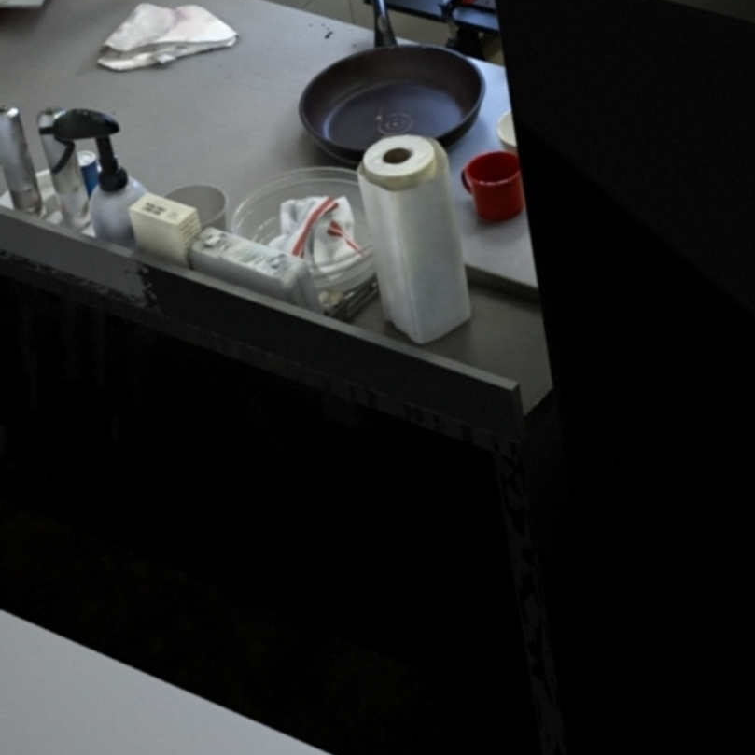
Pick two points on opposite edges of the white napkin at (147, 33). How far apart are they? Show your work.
Physical span ≈ 20.8 cm
Edges: (104, 42), (220, 20)
Span in the image = √((220 − 104)² + (42 − 20)²) = 118 px
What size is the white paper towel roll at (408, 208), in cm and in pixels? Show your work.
Physical span ≈ 31.5 cm
Edges: (397, 136), (429, 341)
Span in the image = √((429 − 397)² + (341 − 136)²) = 207 px
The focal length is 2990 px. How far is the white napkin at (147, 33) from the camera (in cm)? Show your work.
Distance = focal length × physical span ÷ span in the image = 2990 × 20.8 ÷ 118 = 527.1 cm
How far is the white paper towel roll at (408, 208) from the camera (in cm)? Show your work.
Distance = focal length × physical span ÷ span in the image = 2990 × 31.5 ÷ 207 = 455.0 cm
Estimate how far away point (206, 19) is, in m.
5.30
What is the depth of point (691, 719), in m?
4.50
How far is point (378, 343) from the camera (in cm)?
438.0
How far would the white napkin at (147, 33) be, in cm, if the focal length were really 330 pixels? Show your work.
Distance = focal length × physical span ÷ span in the image = 330 × 20.8 ÷ 118 = 58.2 cm
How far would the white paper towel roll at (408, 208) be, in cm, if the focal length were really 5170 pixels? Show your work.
Distance = focal length × physical span ÷ span in the image = 5170 × 31.5 ÷ 207 = 786.7 cm
